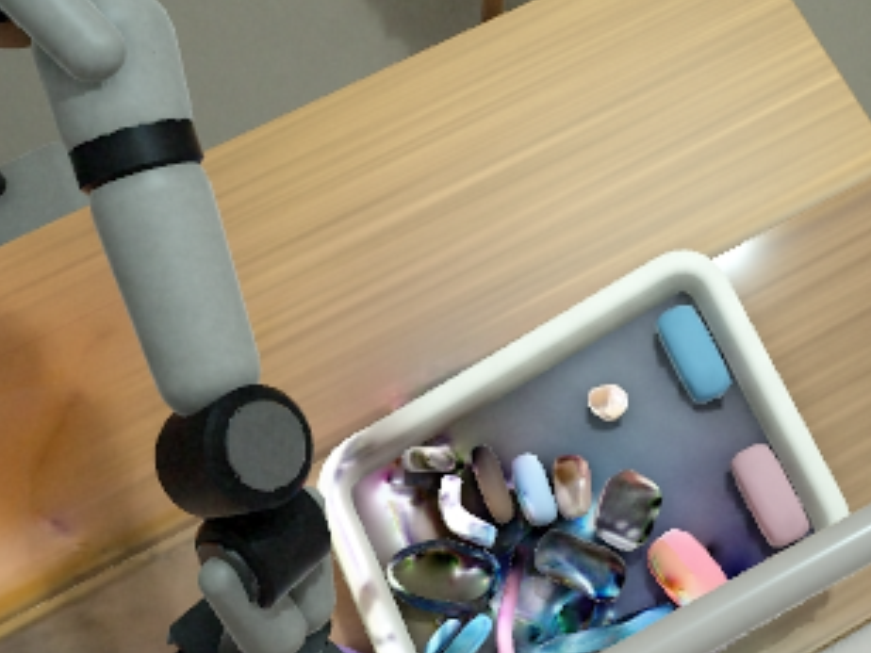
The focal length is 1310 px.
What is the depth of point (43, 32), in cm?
62.7
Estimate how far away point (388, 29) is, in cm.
195.9
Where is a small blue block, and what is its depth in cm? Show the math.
Pixel: (685, 340)
Edge pixels: (670, 308), (715, 398)
Size in pixels = √((715 - 670)² + (398 - 308)²) = 101 px
Real size ≈ 7.3 cm
Depth = focal length · real size / size in pixels = 1310 · 7.3 / 101 = 94.7 cm
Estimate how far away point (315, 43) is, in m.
1.947
